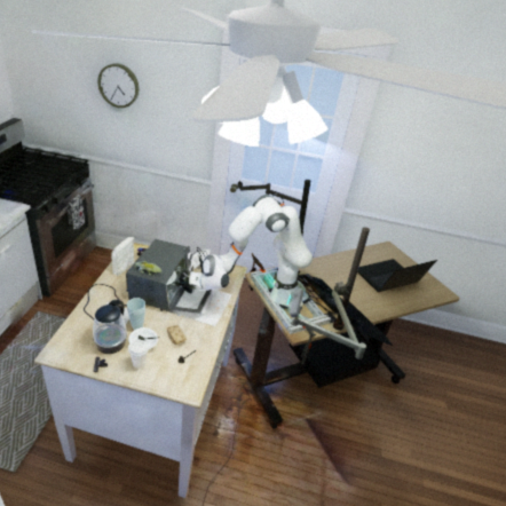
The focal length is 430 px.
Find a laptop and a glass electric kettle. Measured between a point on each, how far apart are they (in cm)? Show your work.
Laptop: at (389, 269), depth ≈ 286.9 cm
Glass electric kettle: at (107, 333), depth ≈ 199.6 cm
Gap in the image plane ≈ 165.0 cm
Depth gap = 286.9 - 199.6 = 87.3 cm
Distance = √(gap in the image plane² + depth gap²) = √(165.0² + 87.3²) = 186.7 cm
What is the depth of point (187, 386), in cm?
196.5
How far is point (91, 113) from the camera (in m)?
3.50
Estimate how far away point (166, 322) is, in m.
2.28
